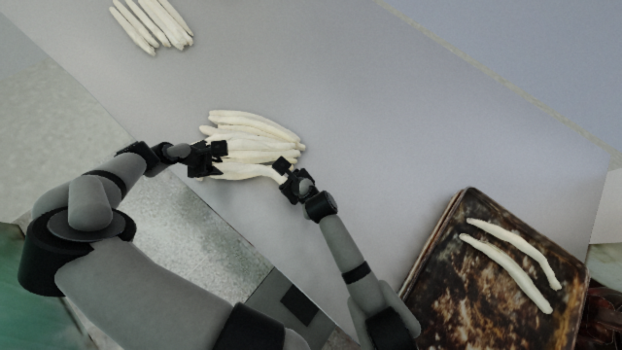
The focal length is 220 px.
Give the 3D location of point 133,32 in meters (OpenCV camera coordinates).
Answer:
(-0.722, -0.579, 0.905)

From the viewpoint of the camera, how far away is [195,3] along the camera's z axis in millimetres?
1044

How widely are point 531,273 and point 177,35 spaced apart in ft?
5.106

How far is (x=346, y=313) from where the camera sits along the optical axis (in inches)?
25.97

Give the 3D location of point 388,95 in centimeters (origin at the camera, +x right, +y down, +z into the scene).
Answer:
(34.2, -35.0, 98.3)

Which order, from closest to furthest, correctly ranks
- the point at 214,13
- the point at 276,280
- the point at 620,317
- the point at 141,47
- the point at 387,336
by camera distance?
1. the point at 387,336
2. the point at 620,317
3. the point at 141,47
4. the point at 214,13
5. the point at 276,280

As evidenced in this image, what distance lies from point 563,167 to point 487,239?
59.5 cm

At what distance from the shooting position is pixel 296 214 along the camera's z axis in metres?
0.747

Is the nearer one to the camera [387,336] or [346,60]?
[387,336]

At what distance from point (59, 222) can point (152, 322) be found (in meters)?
0.150

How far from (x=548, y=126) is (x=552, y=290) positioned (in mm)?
758

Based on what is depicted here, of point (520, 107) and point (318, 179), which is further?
point (520, 107)

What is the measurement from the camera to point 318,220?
51.0cm

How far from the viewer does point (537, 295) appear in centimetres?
67.0

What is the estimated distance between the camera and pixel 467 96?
3.415 ft

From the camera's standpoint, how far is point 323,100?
3.053 feet

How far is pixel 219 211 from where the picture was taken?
2.362 feet
